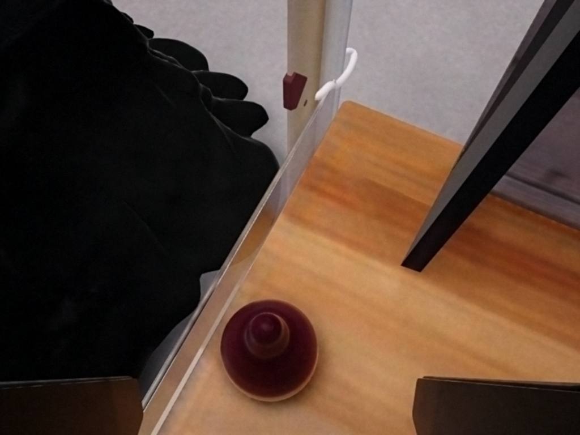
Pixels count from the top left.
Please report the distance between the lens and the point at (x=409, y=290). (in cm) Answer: 18.8 cm
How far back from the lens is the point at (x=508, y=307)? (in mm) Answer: 185 mm
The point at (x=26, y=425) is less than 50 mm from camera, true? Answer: Nope
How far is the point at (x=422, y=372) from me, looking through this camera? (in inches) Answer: 6.9 in
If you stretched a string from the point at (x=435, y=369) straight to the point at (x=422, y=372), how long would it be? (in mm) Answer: 5 mm
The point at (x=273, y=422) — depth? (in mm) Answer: 169 mm
